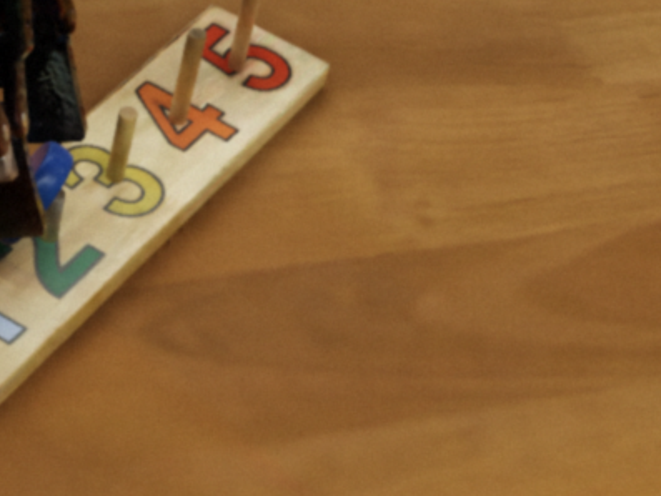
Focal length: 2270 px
[request] Compute the depth of the wooden peg board @ <225, 100> in camera coordinates. Report lengths in cm.
[reply] 84.2 cm.
[request] What distance is point <208, 208> from the camera at? Report lengths in cm.
[reply] Close to 81.6 cm.
[request] Between the wooden peg board @ <225, 100> and point <556, 325>, what's the distance? Report lengths in cm.
[reply] Around 14.9 cm, point to point.
[request] Give the depth of point <645, 383> relative to the camera. Report lengths in cm.
[reply] Its depth is about 79.4 cm.
[request] Point <360, 465> is how far from the camera? Report lengths in cm.
[reply] 74.3 cm.
